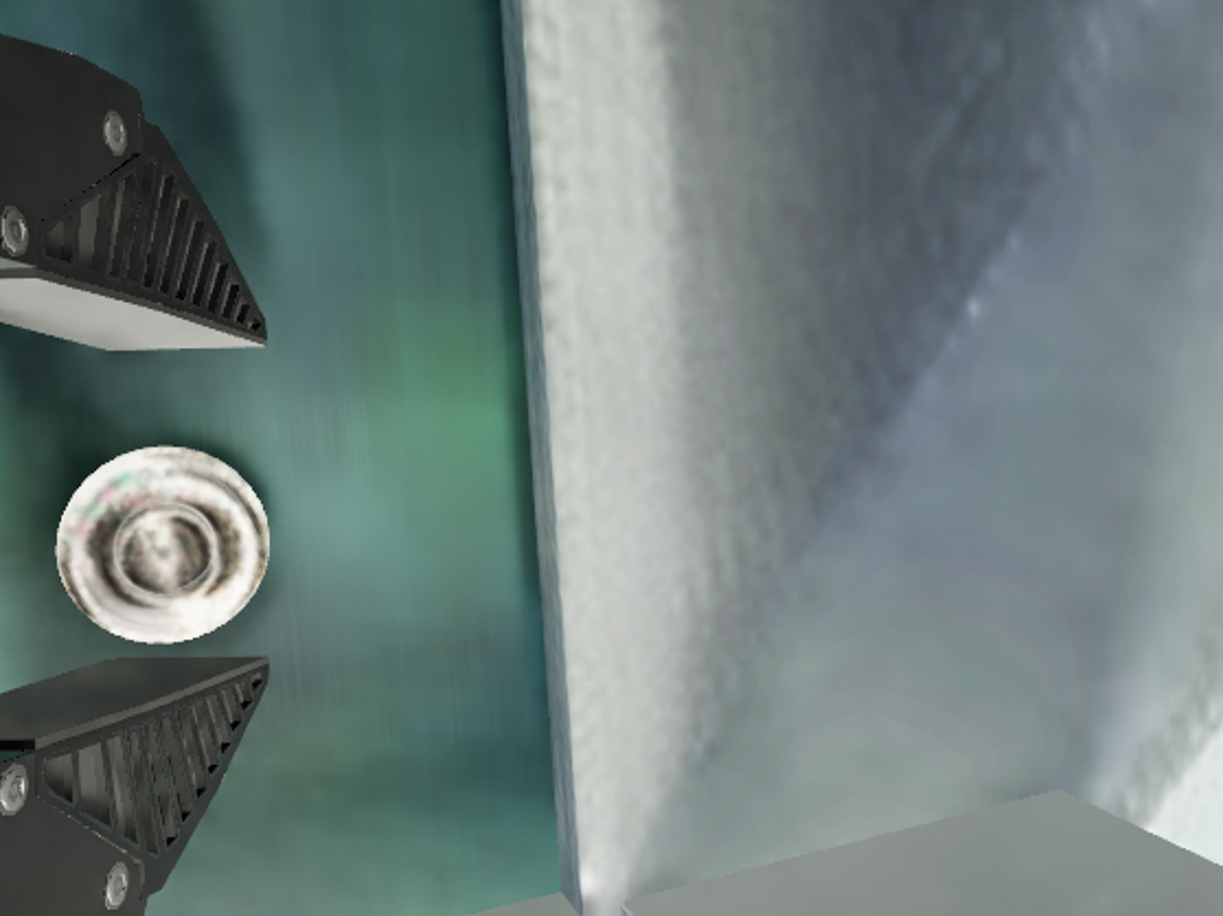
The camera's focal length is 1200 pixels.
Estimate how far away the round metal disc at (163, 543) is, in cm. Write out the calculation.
Actual size ≈ 3.5 cm
Edges: (163, 447), (163, 642)
Size in the image = 642 − 447 = 195 px
Distance = focal length × actual size ÷ size in the image = 1200 × 3.5 ÷ 195 = 21.5 cm
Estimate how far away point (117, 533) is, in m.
0.210
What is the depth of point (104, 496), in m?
0.210
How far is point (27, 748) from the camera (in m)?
0.134
